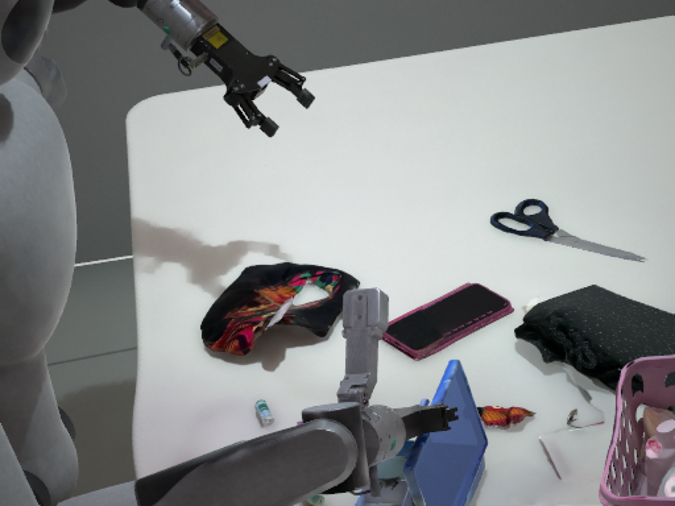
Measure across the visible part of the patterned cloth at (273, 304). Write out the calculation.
Actual span ≈ 20.1 cm
Endpoints: (201, 321), (359, 284)
Span in pixels = √((359 − 201)² + (321 − 284)²) = 162 px
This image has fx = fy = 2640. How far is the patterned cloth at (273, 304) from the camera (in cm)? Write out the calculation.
Depth = focal length × actual span / span in pixels = 2640 × 20.1 / 162 = 327.6 cm
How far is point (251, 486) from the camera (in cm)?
251.5
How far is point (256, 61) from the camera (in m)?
3.164
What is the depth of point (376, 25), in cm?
465.7
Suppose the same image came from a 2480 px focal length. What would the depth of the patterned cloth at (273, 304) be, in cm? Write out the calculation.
Depth = focal length × actual span / span in pixels = 2480 × 20.1 / 162 = 307.7 cm
